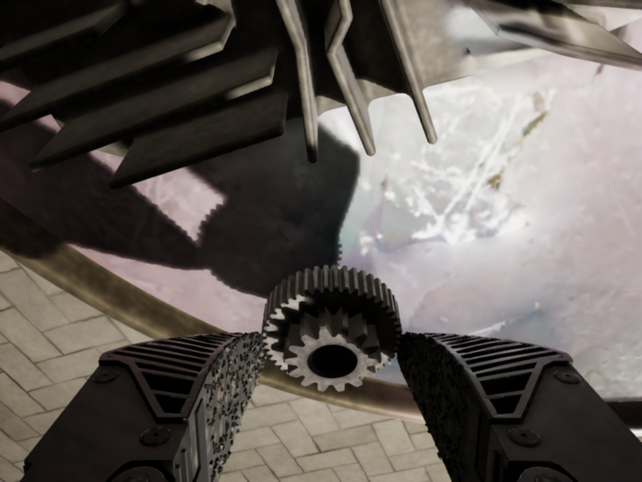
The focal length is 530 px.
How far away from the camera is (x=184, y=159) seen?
0.118 m

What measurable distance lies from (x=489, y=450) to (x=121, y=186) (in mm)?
94

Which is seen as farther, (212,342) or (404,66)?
(212,342)

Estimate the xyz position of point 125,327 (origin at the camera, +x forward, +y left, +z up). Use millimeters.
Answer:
(1504, 551, -242)

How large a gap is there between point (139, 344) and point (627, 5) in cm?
12.1

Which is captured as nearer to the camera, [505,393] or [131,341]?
[505,393]

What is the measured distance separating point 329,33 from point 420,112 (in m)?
0.024

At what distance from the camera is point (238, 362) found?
13.4 centimetres

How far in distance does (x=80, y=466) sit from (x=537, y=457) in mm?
72

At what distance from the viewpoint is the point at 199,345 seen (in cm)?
12.9

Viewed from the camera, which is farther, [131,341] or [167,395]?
[131,341]

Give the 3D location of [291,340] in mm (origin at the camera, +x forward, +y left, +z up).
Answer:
(146, 8, -27)

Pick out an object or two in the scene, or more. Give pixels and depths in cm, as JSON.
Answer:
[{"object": "grey metal gear", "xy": [353, 331], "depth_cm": 14.6}]

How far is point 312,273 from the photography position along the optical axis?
0.498 feet

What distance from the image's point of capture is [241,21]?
0.119 meters

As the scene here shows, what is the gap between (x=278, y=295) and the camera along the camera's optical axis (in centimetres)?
15.2

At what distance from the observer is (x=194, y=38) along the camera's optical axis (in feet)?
0.362

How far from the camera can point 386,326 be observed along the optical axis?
0.152 m
